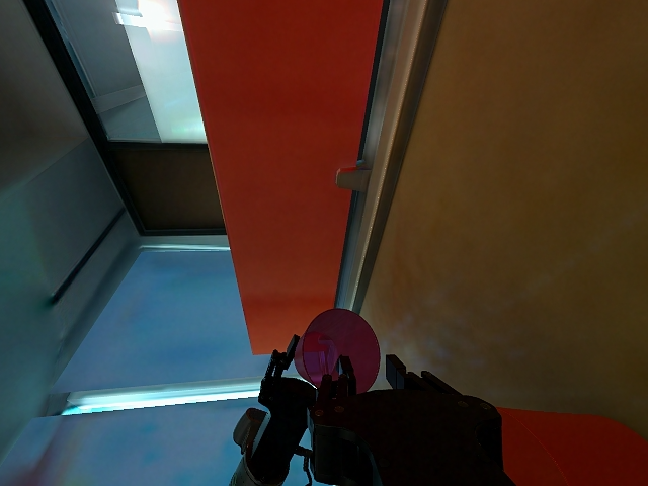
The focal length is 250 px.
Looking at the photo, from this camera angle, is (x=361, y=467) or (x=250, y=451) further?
(x=250, y=451)

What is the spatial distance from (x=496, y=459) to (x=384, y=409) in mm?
51

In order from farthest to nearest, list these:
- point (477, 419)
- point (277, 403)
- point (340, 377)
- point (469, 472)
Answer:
point (277, 403), point (340, 377), point (477, 419), point (469, 472)

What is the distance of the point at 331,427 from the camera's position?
10.6cm

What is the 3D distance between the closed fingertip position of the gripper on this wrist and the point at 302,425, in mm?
157

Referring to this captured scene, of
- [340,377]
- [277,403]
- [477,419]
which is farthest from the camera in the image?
[277,403]

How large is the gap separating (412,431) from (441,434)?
11mm

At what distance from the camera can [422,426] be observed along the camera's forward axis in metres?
0.11

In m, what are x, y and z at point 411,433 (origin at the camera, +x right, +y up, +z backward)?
(0.036, -0.078, -0.102)

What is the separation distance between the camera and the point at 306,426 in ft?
0.91

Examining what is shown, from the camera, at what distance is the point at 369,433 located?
10.2 centimetres

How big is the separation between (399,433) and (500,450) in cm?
5.1

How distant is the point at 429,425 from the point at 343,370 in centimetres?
6.5

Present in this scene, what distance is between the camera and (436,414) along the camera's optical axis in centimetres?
11.4

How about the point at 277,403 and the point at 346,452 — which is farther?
the point at 277,403

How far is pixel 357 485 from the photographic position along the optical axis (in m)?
0.10

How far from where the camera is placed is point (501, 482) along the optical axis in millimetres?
81

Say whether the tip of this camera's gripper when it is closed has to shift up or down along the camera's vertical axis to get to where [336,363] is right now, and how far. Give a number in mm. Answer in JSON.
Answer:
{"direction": "down", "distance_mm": 49}

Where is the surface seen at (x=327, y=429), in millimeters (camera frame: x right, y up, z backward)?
(1, -80, -106)

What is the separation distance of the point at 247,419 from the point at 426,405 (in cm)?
34.4

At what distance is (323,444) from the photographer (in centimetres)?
10.6

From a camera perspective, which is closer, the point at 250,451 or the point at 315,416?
the point at 315,416

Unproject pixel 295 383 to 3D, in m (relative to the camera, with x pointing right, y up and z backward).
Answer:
(-0.034, -0.163, -0.284)

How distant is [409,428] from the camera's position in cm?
10.5

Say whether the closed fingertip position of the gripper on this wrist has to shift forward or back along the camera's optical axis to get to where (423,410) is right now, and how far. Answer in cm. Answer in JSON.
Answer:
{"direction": "back", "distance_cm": 6.6}

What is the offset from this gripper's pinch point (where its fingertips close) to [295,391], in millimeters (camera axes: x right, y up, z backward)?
(-65, -71, -89)
